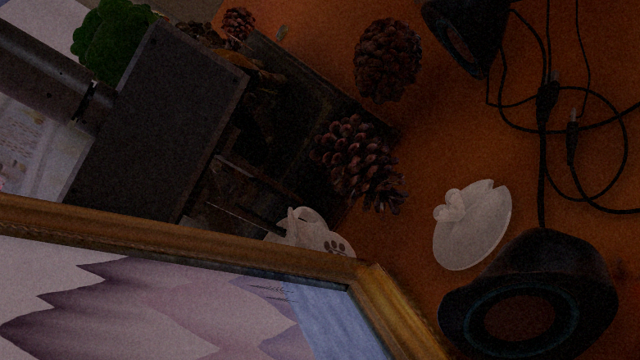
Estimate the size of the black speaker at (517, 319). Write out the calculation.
Actual span ≈ 9.0 cm
Endpoints: (471, 359), (598, 252)
Span in pixels = √((598 − 471)² + (359 − 252)²) = 166 px
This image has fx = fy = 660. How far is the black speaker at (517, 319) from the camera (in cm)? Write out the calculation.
Depth = focal length × actual span ÷ span in pixels = 660 × 9.0 ÷ 166 = 35.8 cm
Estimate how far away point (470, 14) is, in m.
0.526
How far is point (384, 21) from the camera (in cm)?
64.2
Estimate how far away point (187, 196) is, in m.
0.521
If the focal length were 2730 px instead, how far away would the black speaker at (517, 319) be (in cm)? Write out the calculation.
Depth = focal length × actual span ÷ span in pixels = 2730 × 9.0 ÷ 166 = 148.0 cm
